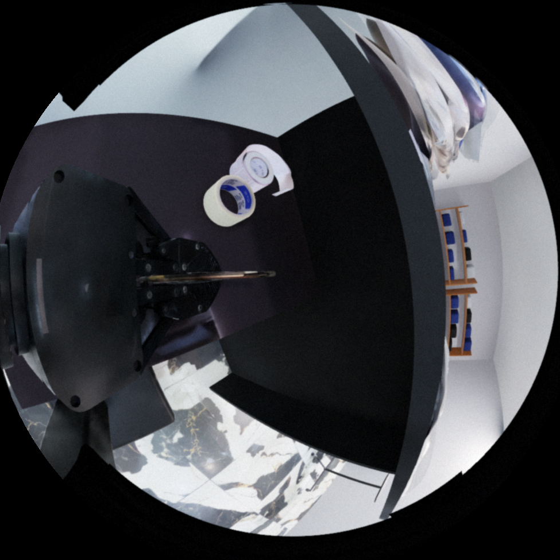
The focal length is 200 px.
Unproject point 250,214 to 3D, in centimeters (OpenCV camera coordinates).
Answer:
(-5.7, -12.4, 37.0)

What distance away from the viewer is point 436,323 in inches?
4.44

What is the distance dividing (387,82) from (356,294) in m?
0.49

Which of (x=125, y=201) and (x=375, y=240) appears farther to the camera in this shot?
(x=375, y=240)

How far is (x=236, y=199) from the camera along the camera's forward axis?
1.319 feet

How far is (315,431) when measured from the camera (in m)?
0.62

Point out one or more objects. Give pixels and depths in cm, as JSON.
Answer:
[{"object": "translucent bag", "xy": [471, 153], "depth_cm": 11.1}, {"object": "packing tape roll", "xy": [215, 203], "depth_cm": 32.3}]

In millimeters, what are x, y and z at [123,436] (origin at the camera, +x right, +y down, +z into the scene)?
(-692, 675, 509)

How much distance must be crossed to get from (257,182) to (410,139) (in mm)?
344

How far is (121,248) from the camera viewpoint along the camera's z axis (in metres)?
0.06

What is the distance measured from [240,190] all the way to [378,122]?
32.8cm

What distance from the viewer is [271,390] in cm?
94.8

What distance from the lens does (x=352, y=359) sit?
0.58 metres

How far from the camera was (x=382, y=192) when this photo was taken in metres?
0.40

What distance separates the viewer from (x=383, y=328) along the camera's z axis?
0.49 m

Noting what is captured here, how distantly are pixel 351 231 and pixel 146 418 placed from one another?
1.07 metres

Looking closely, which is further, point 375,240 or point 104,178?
point 375,240

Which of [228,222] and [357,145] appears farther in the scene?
[357,145]
